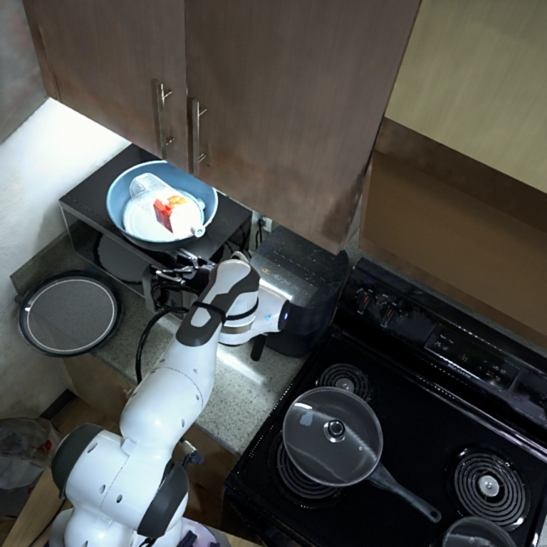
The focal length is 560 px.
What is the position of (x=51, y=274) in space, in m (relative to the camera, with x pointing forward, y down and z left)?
(1.810, 0.003, 0.719)

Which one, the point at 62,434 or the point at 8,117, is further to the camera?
the point at 62,434

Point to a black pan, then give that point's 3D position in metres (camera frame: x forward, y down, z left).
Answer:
(387,481), at (1.415, 0.526, -0.288)

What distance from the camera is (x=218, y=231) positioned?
1626 mm

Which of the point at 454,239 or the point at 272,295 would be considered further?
the point at 272,295

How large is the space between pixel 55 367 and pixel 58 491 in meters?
0.797

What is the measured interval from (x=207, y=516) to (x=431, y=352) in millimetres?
1250

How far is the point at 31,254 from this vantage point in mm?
1712

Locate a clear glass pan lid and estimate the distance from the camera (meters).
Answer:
(351, 431), 1.459 meters

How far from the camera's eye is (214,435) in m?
1.566

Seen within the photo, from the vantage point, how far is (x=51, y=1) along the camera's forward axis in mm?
1177

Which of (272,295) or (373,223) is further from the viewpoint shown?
(272,295)

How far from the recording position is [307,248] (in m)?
1.600

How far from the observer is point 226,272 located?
107.0cm

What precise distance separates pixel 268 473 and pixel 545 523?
2.533 feet

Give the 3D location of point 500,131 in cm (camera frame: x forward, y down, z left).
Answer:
(82.4, -21.0, -33.5)

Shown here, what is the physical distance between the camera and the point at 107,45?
1176 mm

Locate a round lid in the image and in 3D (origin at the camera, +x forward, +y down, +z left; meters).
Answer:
(89, 318), at (1.732, 0.138, 0.571)

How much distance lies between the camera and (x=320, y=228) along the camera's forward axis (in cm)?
119.8

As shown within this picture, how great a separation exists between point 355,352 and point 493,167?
93.2cm
